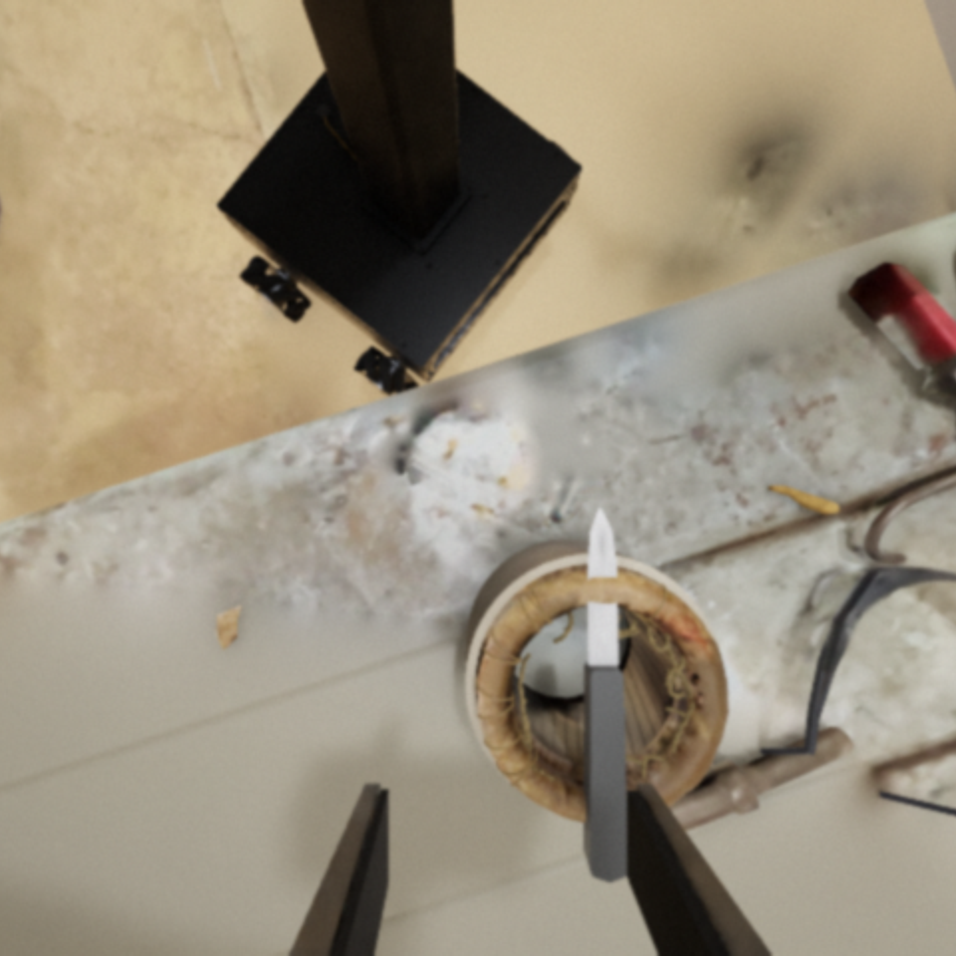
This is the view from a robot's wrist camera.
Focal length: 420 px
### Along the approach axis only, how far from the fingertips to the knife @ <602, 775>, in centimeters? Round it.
approximately 9 centimeters

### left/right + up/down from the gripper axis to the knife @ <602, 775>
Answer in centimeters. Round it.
right: 5 centimeters, down: 5 centimeters

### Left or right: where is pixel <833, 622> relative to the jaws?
right

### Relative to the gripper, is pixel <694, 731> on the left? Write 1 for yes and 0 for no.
0

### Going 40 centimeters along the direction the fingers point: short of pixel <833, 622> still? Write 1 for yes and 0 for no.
0

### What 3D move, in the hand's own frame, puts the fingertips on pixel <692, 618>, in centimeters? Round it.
right: 10 centimeters, up: 2 centimeters, forward: 10 centimeters

